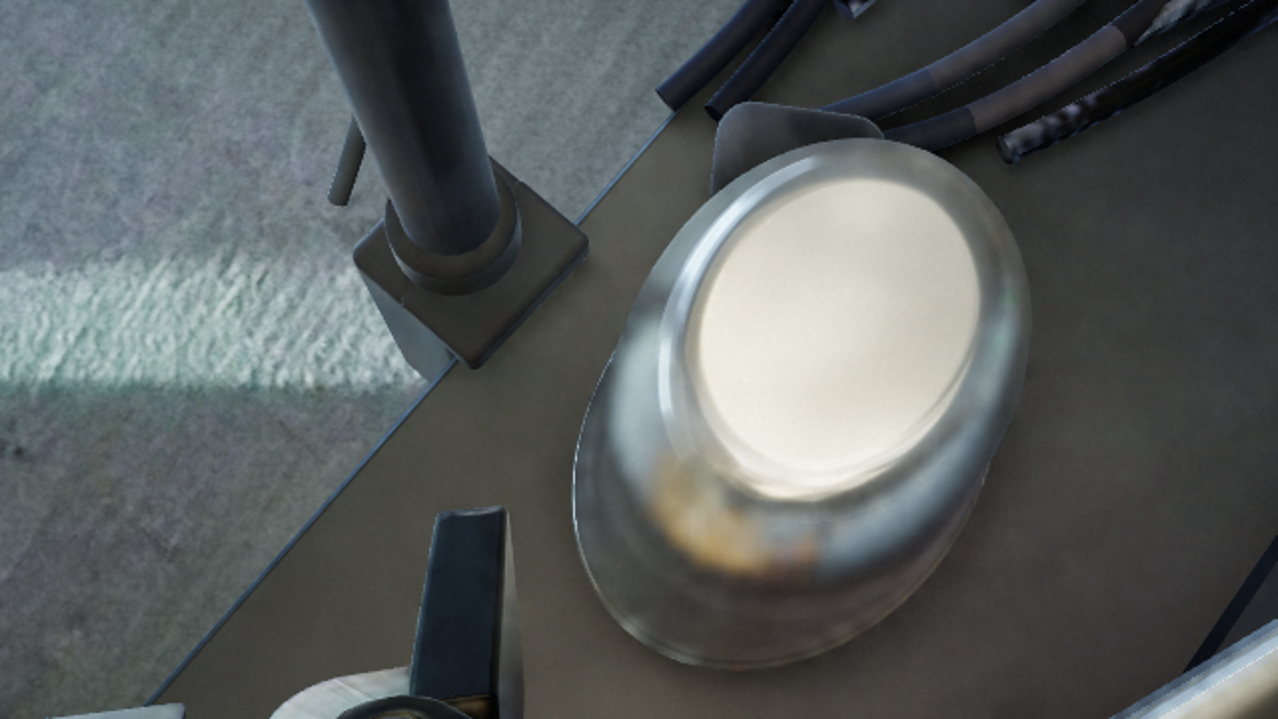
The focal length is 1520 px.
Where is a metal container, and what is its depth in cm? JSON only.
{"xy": [755, 364], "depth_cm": 22.9}
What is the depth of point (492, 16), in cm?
117.9
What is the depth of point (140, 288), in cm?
111.5
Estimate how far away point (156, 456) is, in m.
1.08
